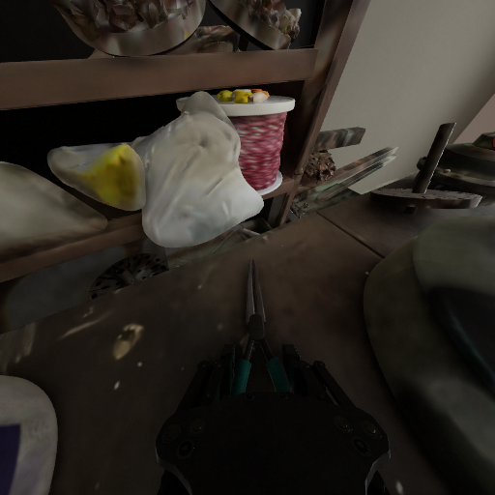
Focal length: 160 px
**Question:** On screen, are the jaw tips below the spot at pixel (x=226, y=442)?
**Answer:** no

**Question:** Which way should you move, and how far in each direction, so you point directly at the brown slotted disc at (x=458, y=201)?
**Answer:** 0.289 meters to the right, then 0.158 meters up

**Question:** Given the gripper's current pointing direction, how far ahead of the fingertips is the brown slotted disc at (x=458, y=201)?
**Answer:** 0.079 meters

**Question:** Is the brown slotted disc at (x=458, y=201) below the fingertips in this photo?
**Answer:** no

